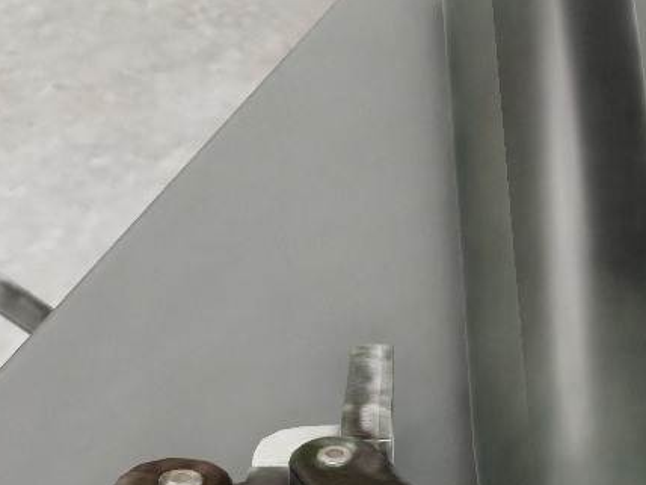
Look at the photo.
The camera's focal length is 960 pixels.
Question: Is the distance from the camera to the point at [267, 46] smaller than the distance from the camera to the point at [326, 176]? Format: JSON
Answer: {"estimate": false}

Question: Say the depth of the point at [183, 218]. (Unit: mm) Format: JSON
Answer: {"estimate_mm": 199}

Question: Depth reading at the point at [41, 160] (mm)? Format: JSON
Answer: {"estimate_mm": 1068}

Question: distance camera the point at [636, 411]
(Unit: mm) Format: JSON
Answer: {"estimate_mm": 151}

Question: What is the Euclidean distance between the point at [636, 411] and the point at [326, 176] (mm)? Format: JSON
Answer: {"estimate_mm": 85}

